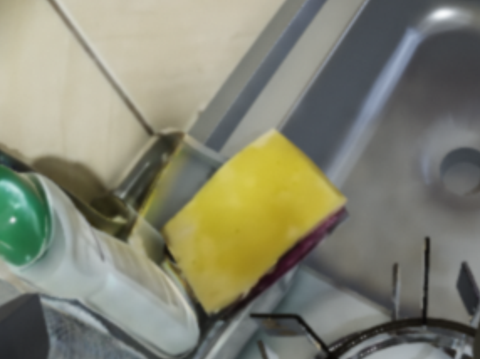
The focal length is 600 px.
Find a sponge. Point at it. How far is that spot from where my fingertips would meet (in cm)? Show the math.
Where the fingertips would meet: at (263, 327), depth: about 11.6 cm
Sponge: at (249, 225), depth: about 40.8 cm
Ahead = object depth - fingertip depth = 40.8 - 11.6 = 29.2 cm
Right of the fingertips: about -0.6 cm
Down from the fingertips: about 0.5 cm
Distance = sqrt(ahead^2 + right^2 + down^2) = sqrt(29.2^2 + (-0.6)^2 + 0.5^2) = 29.2 cm
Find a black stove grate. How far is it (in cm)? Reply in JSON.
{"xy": [277, 327], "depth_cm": 33.7}
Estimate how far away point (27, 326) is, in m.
0.106
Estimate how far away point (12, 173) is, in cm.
25.3
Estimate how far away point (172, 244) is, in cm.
42.3
